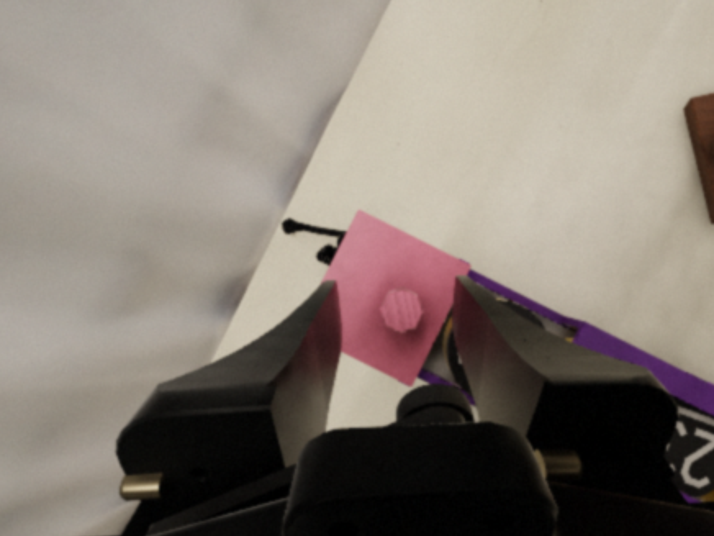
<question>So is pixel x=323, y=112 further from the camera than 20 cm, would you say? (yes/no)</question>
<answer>Yes</answer>
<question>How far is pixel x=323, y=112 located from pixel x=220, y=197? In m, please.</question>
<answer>0.140 m</answer>
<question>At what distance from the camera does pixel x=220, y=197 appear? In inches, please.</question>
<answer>12.7 in</answer>
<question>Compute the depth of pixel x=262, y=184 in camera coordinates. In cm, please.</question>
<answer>35.6 cm</answer>
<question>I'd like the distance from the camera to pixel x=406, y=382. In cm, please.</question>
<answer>15.8 cm</answer>
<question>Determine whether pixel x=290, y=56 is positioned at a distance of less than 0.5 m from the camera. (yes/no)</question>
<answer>Yes</answer>
